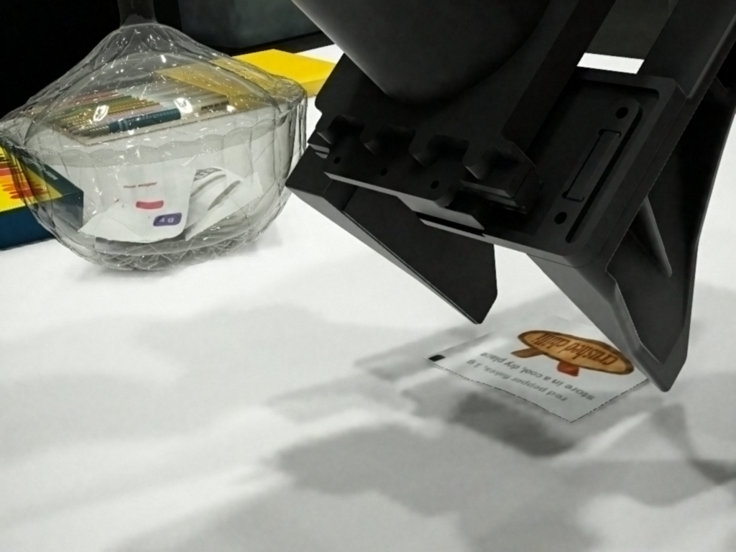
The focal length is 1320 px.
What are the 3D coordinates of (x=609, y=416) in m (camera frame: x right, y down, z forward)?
(0.067, 0.039, 0.368)

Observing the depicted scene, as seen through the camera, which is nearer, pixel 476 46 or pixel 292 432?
pixel 476 46

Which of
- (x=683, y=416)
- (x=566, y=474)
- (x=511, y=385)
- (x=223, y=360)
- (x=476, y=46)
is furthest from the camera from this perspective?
(x=223, y=360)

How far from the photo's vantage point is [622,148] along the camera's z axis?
1.014ft

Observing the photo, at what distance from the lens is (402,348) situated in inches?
16.82

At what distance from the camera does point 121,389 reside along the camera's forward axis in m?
0.418

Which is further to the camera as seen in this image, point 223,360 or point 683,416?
point 223,360

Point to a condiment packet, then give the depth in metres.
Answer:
[575, 376], 0.387 metres

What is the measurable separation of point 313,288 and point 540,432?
0.146 metres

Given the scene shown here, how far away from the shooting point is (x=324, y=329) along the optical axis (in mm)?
449

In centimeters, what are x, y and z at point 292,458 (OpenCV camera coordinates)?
(-2.1, 5.0, 36.3)

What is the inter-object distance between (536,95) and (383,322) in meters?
0.151

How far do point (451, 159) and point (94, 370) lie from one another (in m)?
0.167

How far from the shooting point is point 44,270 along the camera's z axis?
53.7 cm

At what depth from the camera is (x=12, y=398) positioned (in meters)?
0.419

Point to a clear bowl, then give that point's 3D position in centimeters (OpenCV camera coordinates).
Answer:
(116, 193), at (-9.3, -3.0, 48.7)

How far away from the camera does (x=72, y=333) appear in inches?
18.43

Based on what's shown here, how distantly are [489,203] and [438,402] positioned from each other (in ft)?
0.281

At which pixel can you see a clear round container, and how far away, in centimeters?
(100,111), 49.2 centimeters

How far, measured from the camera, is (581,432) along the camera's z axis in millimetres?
361
